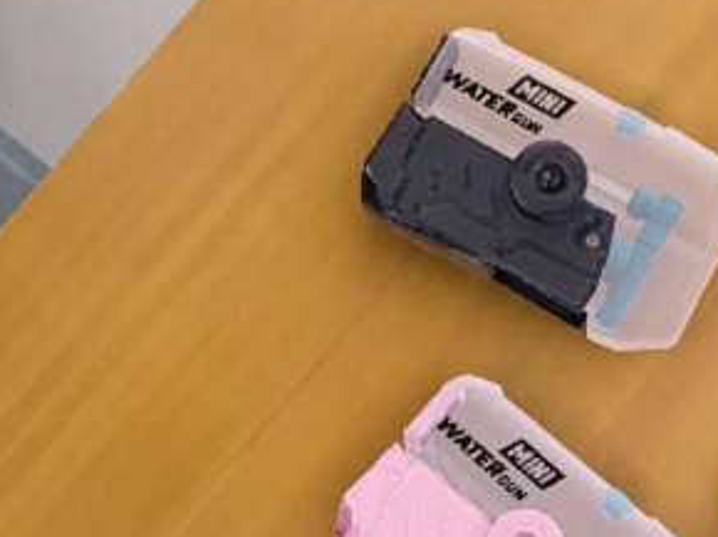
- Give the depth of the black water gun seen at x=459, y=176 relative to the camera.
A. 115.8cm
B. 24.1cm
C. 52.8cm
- A
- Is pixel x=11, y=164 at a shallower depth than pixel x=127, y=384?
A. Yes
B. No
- B
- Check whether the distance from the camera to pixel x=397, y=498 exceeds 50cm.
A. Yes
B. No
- A
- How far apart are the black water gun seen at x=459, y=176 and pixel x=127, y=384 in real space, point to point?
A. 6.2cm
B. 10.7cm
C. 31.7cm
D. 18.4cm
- B
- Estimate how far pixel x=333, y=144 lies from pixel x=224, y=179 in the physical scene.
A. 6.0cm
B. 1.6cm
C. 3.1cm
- C
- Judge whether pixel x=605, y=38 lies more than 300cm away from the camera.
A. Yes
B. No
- B
